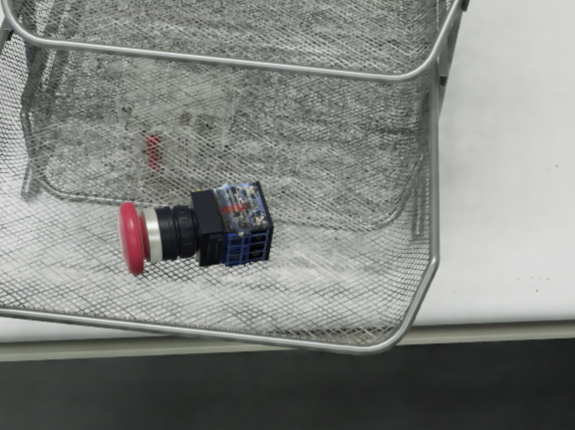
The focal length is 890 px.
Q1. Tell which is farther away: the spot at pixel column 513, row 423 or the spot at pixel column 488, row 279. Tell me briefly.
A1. The spot at pixel column 513, row 423, by depth.

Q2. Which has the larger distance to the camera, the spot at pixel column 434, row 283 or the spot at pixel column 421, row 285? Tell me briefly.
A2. It's the spot at pixel column 434, row 283.

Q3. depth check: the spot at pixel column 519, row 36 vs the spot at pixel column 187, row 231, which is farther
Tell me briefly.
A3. The more distant is the spot at pixel column 519, row 36.

